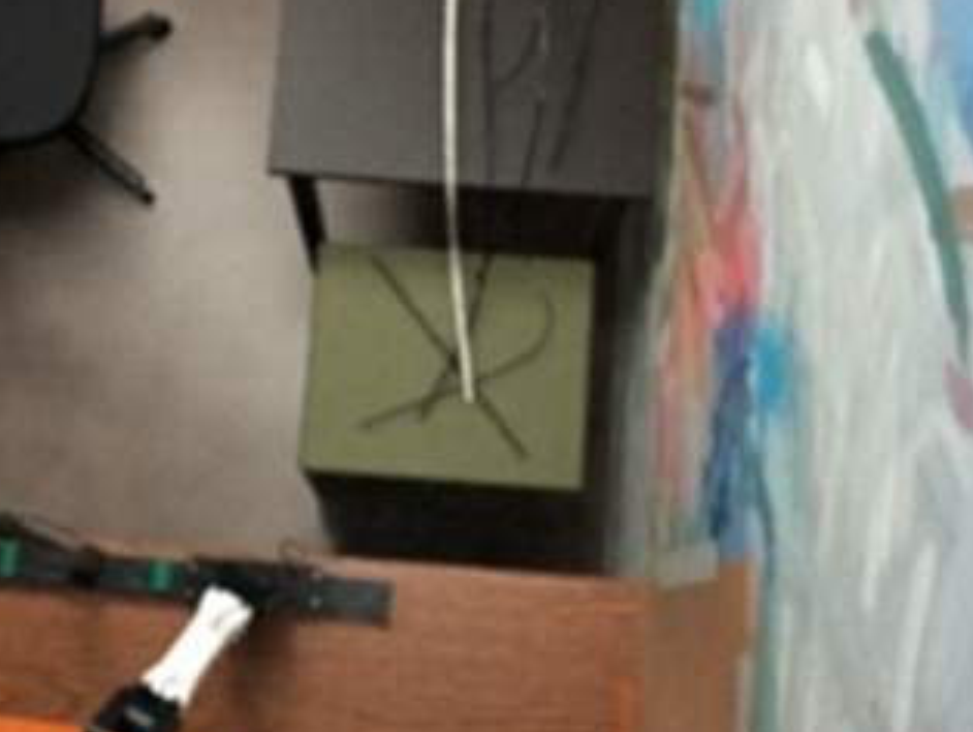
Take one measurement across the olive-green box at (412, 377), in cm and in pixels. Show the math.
Real span ~ 47.7 cm
Edge pixels: (307, 369), (588, 391)
Apparent span = sqrt((588 - 307)**2 + (391 - 369)**2) = 282 px
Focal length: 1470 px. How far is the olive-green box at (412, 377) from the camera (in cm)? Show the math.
Distance from the camera = focal length * real span / apparent span = 1470 * 47.7 / 282 = 248.6 cm
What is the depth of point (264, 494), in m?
2.960
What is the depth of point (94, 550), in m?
2.158
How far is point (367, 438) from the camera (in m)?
2.473
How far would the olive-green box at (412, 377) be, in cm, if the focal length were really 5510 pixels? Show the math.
Distance from the camera = focal length * real span / apparent span = 5510 * 47.7 / 282 = 932.0 cm
